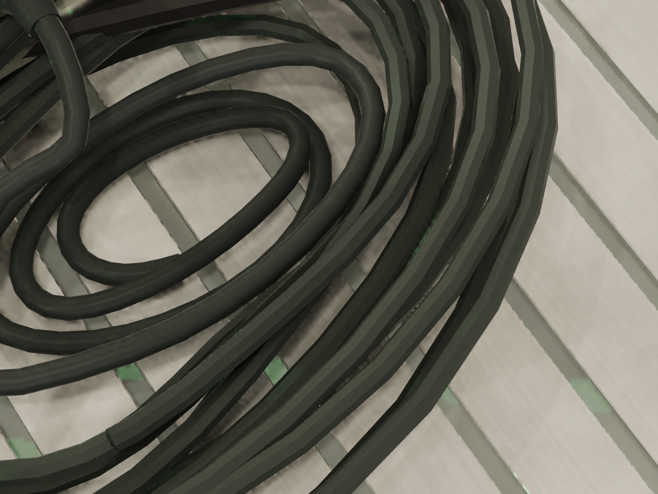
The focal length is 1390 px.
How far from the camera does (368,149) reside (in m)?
0.33

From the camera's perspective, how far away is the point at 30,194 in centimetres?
33.9

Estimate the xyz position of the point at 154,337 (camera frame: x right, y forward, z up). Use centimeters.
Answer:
(-3.9, 30.9, -2.0)

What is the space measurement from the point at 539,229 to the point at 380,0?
0.07 metres

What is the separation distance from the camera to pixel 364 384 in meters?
0.31

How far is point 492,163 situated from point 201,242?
7.4 centimetres

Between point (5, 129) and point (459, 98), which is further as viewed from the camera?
point (459, 98)

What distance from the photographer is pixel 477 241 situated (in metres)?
0.32

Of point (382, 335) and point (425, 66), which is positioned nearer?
point (382, 335)

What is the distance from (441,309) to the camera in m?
0.32

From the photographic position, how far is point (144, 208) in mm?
353

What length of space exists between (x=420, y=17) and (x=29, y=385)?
0.426ft

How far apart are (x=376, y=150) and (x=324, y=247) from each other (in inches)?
1.07

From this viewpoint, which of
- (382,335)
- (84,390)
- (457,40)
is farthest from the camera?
(457,40)

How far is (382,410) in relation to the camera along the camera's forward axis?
1.098 feet

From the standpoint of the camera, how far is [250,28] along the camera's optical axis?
14.40 inches

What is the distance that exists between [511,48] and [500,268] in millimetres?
65

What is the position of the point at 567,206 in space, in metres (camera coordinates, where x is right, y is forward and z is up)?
(0.061, 0.356, 0.010)

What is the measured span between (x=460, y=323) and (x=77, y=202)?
3.98 inches

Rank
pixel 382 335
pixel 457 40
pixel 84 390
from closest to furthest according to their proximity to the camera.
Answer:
pixel 382 335 → pixel 84 390 → pixel 457 40

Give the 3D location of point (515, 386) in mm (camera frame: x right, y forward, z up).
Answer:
(45, 338, -34)

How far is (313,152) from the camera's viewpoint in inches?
13.94

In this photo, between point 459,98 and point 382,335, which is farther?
point 459,98
